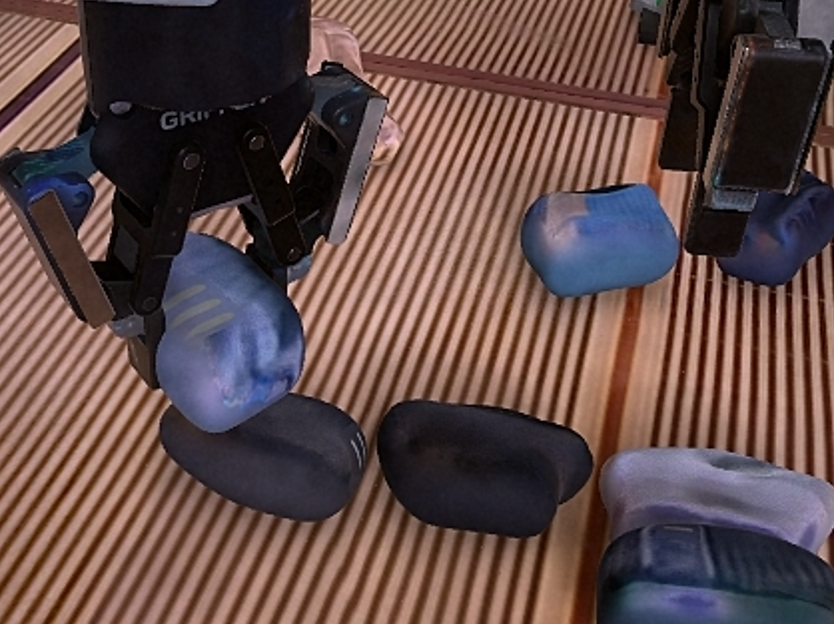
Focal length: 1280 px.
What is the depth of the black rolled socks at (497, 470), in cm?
52.8
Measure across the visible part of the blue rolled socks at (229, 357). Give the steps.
Physical size ≈ 7.1 cm
Edge pixels: (221, 432), (242, 251)
Size in pixels = √((242 − 221)² + (432 − 251)²) = 182 px
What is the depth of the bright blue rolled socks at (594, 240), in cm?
65.7
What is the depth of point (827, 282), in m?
0.689
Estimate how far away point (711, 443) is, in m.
0.579
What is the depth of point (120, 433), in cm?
57.4
